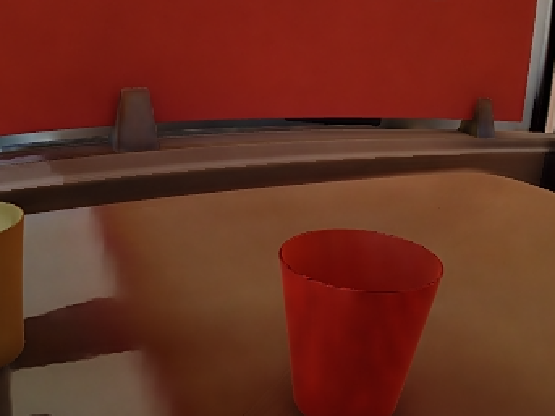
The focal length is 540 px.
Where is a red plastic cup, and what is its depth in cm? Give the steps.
Location: (363, 358)
Opposite edges: (286, 330), (423, 330)
Apparent size = 423 - 286 = 137 px
Actual size: about 6.2 cm
Depth = focal length * actual size / apparent size = 540 * 6.2 / 137 = 24.4 cm
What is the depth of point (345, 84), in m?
0.735
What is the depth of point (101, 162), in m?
0.552
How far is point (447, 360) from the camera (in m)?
0.321
